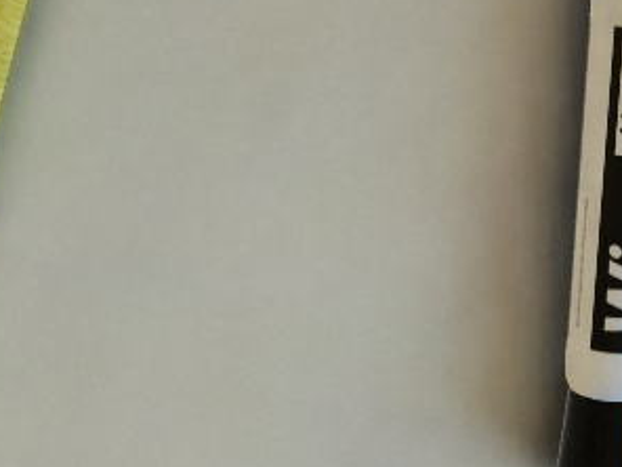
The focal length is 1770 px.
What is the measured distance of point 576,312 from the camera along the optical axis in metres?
0.349

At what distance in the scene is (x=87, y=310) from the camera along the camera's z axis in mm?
359

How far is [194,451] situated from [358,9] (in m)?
0.098

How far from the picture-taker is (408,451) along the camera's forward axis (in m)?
0.370

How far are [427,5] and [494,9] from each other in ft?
0.043

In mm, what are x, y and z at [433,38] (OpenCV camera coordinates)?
(24, -38, 348)

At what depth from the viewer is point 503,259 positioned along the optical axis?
0.360 metres

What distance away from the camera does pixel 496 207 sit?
357 mm

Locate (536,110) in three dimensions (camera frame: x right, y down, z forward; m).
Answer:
(0.044, -0.024, 0.352)

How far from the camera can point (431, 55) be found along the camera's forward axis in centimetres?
34.9

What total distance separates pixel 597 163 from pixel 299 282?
0.064 metres

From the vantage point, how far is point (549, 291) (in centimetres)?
36.2

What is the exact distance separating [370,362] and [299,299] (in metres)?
0.020

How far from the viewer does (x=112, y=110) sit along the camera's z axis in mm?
348

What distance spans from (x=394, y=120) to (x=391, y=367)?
51mm

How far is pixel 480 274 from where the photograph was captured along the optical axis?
36.1 centimetres

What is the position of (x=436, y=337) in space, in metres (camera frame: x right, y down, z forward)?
(0.026, 0.021, 0.364)
